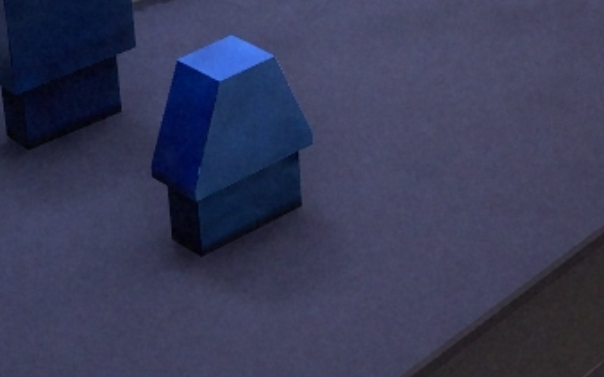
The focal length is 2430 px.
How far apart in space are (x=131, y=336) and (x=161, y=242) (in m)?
0.023

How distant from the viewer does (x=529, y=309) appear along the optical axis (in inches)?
12.75

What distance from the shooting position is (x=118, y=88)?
1.174 ft

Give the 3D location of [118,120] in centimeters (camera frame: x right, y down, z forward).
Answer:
(-2.7, -1.0, 35.8)

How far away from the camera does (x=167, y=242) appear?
12.93 inches

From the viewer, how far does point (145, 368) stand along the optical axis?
303mm

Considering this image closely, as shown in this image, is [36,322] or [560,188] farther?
[560,188]

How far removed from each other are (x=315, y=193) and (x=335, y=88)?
0.100 feet

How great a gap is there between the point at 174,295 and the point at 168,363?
0.015m

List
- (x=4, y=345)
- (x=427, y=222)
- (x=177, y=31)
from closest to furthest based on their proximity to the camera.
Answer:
(x=4, y=345), (x=427, y=222), (x=177, y=31)

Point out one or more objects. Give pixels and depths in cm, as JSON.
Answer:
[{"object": "small blue upright block", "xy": [251, 168], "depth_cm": 32.3}]

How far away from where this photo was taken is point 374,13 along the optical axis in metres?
0.384

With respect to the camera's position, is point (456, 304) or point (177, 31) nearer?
point (456, 304)

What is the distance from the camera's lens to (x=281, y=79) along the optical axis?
321 mm

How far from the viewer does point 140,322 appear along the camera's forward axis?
31.2cm

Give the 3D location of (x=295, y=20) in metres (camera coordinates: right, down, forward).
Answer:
(-0.001, -0.026, 0.383)

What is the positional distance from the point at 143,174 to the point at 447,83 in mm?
50

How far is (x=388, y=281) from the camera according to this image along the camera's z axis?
0.318 m
